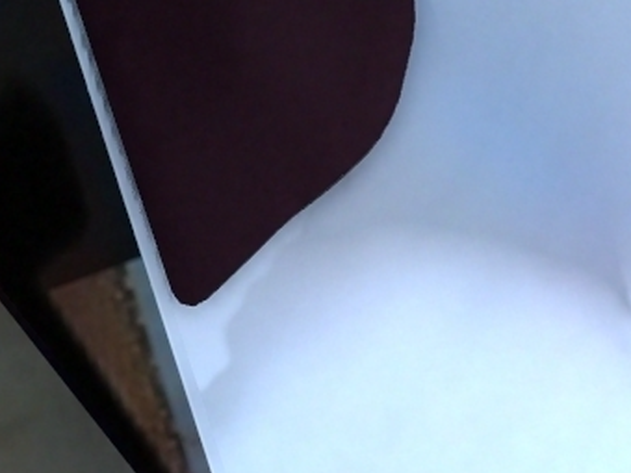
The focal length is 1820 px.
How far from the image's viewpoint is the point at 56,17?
889 millimetres

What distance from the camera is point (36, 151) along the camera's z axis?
0.879m

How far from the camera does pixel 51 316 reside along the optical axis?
865 millimetres

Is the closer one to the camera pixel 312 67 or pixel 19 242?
pixel 312 67

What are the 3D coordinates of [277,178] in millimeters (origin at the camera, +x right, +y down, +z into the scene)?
(-13, -20, 638)

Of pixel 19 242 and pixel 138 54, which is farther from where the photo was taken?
pixel 19 242

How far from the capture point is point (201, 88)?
643 mm

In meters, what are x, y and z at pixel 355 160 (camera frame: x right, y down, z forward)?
(0.014, -0.027, 0.639)

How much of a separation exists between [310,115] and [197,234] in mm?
58

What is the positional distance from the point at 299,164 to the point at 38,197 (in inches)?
10.62

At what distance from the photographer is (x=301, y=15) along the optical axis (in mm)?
640

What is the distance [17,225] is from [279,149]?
0.271 metres

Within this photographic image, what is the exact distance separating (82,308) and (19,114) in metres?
0.102

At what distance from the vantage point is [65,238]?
2.853ft

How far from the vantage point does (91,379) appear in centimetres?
85.7

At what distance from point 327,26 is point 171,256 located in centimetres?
9.8

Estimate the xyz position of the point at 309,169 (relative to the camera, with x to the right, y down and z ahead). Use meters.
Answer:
(-0.002, -0.023, 0.637)

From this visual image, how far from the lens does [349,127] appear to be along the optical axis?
63.7 centimetres

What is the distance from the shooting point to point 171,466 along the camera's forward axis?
2.771 feet

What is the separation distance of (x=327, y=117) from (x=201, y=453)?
0.843 feet

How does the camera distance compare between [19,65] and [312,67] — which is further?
[19,65]
